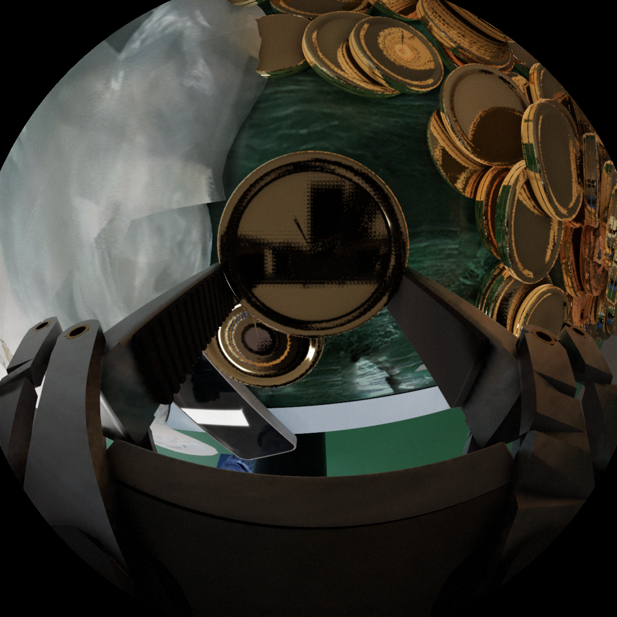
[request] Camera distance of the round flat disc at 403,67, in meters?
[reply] The round flat disc at 403,67 sits about 0.071m away.
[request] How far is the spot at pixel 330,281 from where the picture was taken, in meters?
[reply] I'd say 0.088m.
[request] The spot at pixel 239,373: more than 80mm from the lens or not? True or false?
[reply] True
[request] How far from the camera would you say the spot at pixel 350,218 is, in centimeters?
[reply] Somewhere near 7.8cm.
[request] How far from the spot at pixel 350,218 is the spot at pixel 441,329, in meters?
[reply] It's about 0.048m.
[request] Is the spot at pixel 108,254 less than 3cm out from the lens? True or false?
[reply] False
